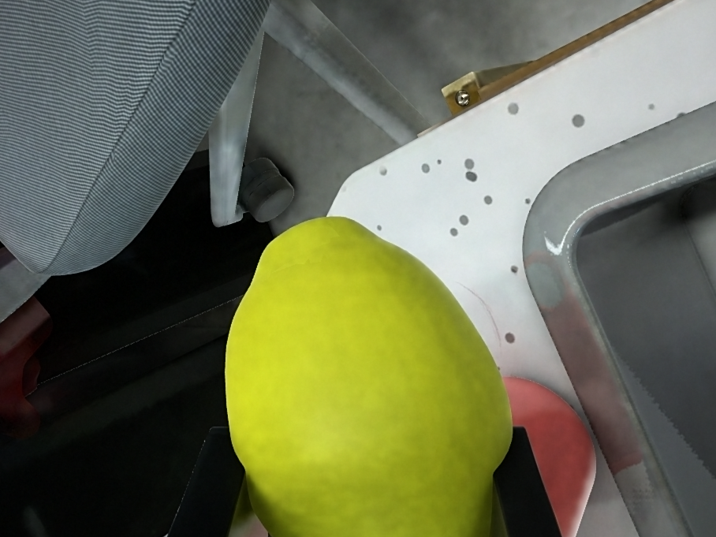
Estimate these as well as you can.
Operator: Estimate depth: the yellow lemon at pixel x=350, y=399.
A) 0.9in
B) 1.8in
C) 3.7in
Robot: C
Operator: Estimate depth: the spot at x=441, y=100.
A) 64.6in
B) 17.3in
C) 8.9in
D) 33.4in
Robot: D
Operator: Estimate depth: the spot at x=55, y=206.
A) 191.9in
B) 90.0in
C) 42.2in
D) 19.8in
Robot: D
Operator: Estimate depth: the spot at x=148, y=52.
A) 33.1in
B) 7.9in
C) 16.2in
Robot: C
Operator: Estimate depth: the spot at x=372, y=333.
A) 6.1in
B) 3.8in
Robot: B
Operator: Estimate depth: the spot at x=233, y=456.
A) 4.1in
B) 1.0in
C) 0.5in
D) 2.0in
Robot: A
